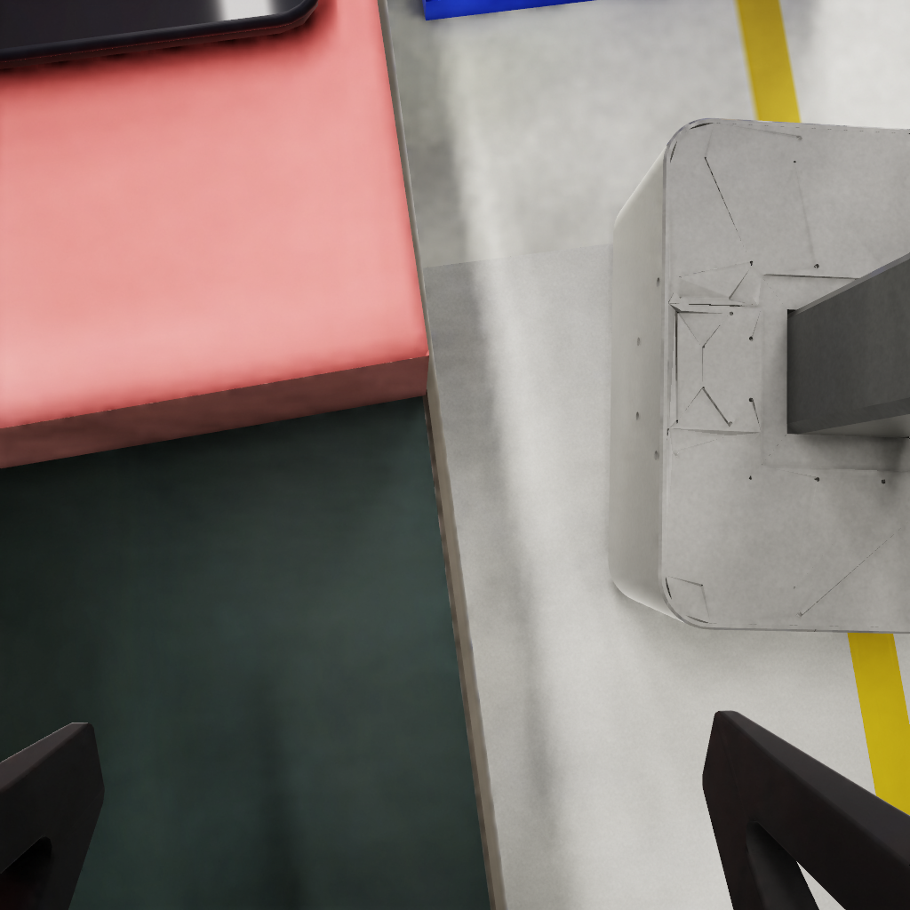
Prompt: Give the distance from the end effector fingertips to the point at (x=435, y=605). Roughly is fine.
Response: roughly 3 inches

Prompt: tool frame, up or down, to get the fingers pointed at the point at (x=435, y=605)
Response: down

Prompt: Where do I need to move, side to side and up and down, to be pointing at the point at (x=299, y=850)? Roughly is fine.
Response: left 1 inch, then down 3 inches

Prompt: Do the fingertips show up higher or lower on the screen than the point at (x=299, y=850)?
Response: higher

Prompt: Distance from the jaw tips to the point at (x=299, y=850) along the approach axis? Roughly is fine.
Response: roughly 2 inches

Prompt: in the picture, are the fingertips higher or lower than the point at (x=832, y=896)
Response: higher

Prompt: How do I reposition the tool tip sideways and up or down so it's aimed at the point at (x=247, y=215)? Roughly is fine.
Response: left 1 inch, then up 3 inches

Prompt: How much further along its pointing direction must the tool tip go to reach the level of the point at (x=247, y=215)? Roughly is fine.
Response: roughly 2 inches

